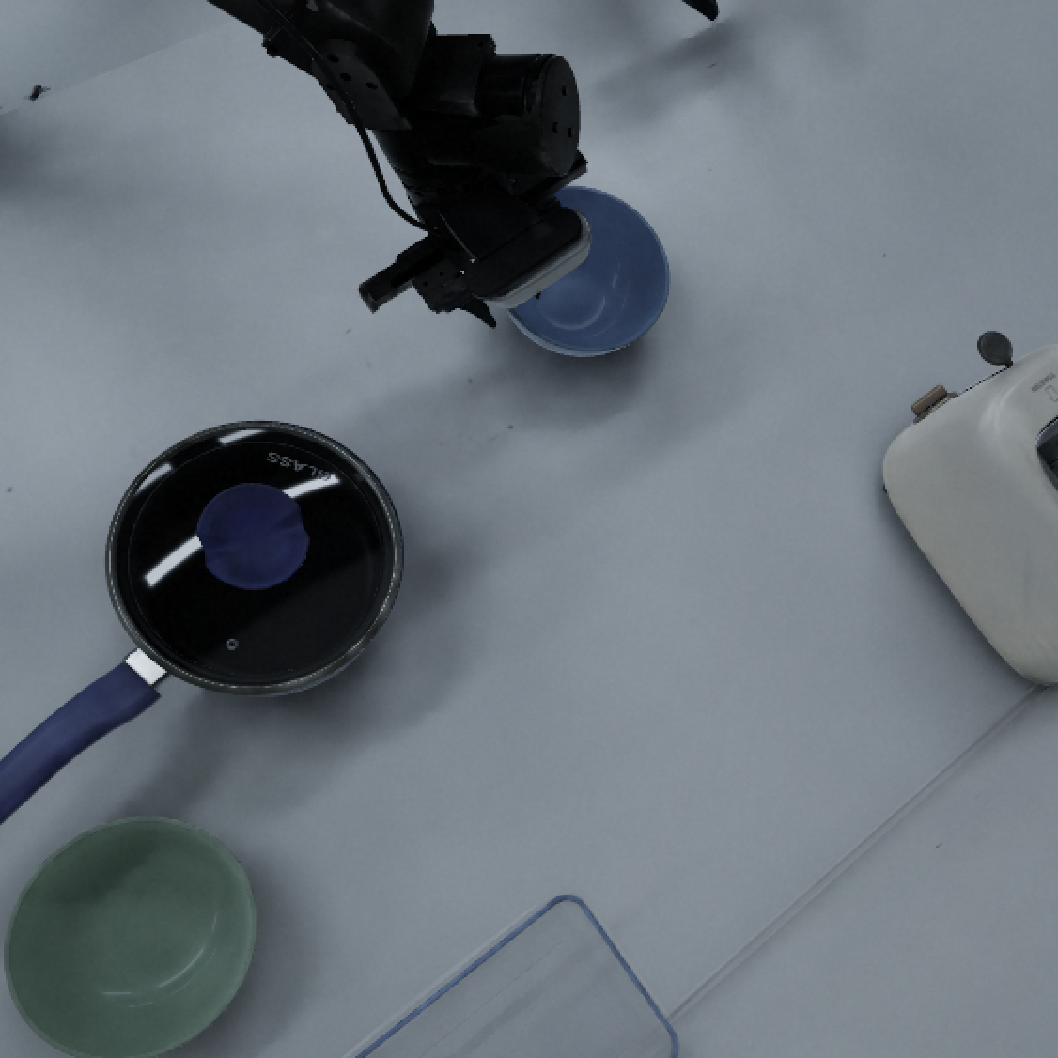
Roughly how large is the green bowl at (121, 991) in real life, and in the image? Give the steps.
Physical span ≈ 13.5 cm
Opposite edges: (48, 857), (213, 1022)
Apparent span = √((213 - 48)² + (1022 - 857)²) = 233 px
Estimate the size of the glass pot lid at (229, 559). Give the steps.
Physical span ≈ 17.0 cm
Opposite edges: (105, 559), (401, 559)
Apparent span = 401 - 105 = 296 px
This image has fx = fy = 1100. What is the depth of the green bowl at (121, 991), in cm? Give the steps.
Depth = focal length × physical span / apparent span = 1100 × 13.5 / 233 = 63.7 cm
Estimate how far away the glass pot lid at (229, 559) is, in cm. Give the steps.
Depth = focal length × physical span / apparent span = 1100 × 17.0 / 296 = 63.2 cm
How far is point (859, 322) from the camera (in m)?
0.930
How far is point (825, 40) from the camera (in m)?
0.994
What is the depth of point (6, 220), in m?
0.770
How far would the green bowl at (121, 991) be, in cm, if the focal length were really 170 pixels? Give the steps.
Depth = focal length × physical span / apparent span = 170 × 13.5 / 233 = 9.8 cm
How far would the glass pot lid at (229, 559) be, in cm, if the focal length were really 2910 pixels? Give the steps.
Depth = focal length × physical span / apparent span = 2910 × 17.0 / 296 = 167.1 cm
